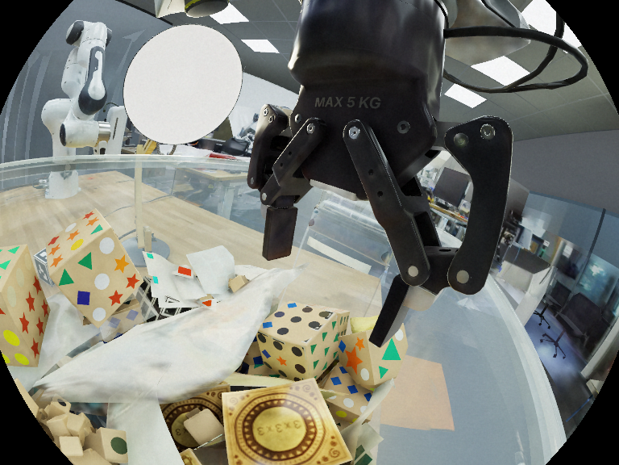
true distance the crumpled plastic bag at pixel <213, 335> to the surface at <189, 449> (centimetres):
10.3
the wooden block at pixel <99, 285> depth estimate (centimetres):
10.5
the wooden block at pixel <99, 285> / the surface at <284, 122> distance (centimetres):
16.4
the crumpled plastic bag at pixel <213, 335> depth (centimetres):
16.1
